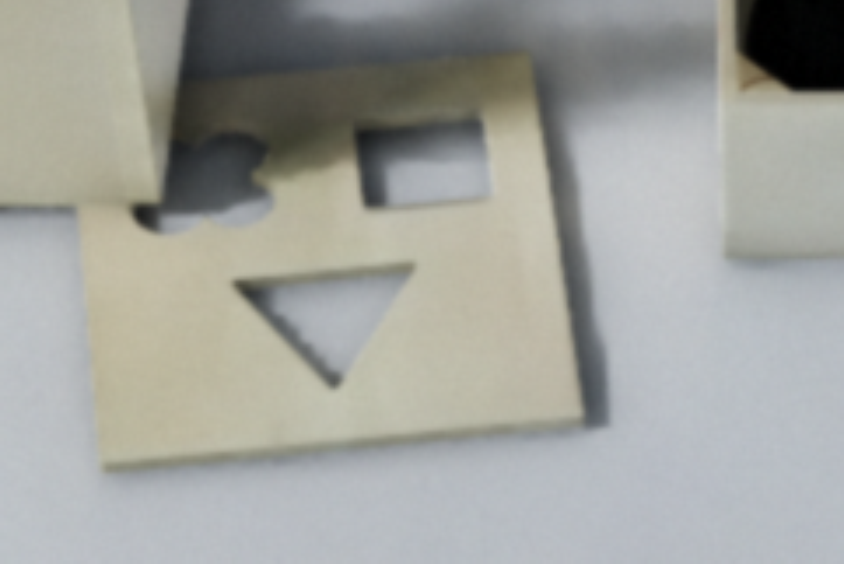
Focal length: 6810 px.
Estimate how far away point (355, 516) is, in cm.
177.2
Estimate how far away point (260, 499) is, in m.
1.776
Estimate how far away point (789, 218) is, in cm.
182.5
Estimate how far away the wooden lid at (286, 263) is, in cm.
182.5
